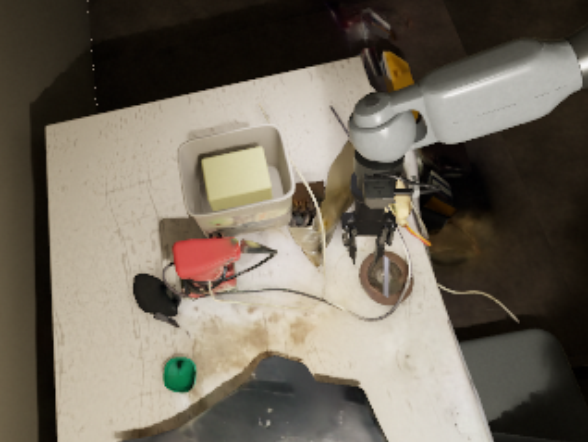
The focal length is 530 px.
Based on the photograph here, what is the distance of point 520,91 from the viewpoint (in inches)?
28.40

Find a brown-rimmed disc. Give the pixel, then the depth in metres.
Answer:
(394, 269), 1.064 metres

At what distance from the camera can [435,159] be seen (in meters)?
1.942

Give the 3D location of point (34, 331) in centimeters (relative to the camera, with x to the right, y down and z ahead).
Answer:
(-61.6, 26.0, 119.6)

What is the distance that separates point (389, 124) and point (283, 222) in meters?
0.378

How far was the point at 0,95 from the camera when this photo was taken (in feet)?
4.031

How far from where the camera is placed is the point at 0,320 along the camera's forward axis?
105.2 centimetres

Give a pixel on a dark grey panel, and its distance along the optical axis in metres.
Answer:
[287, 417], 0.910 metres

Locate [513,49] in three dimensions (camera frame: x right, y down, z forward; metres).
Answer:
(0.278, -0.226, 0.725)

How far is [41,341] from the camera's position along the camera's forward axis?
122.7cm

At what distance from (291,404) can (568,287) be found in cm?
130.0

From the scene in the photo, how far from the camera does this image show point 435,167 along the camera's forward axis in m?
1.956

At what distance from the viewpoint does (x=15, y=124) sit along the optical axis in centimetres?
128.6

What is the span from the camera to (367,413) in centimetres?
92.3

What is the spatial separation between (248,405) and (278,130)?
0.485 m
